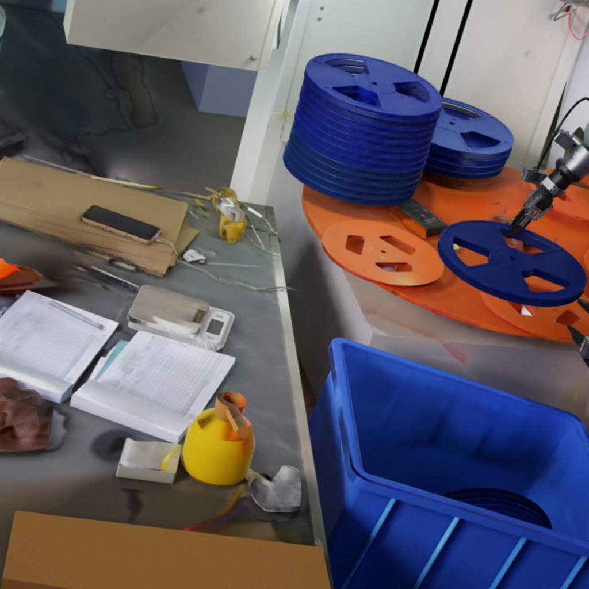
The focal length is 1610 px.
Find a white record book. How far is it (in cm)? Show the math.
Location: (139, 389)
Edge pixels: (97, 361), (208, 401)
Span in the image = √((208 − 97)² + (401 − 361)²) = 118 px
Real span ≈ 22.8 cm
Depth = focal length × real span ÷ span in the image = 1610 × 22.8 ÷ 118 = 311.1 cm
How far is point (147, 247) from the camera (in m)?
3.478
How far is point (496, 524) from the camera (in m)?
2.987
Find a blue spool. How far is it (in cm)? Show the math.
Location: (340, 80)
Edge pixels: (305, 68), (440, 107)
Span in the image = √((440 − 305)² + (107 − 68)²) = 141 px
Real span ≈ 32.7 cm
Depth = focal length × real span ÷ span in the image = 1610 × 32.7 ÷ 141 = 373.4 cm
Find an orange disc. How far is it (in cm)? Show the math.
Location: (375, 267)
Edge pixels: (322, 234), (442, 274)
Span in the image = √((442 − 322)² + (274 − 234)²) = 126 px
Real span ≈ 28.0 cm
Depth = focal length × real span ÷ span in the image = 1610 × 28.0 ÷ 126 = 357.8 cm
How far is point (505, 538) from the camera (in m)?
3.033
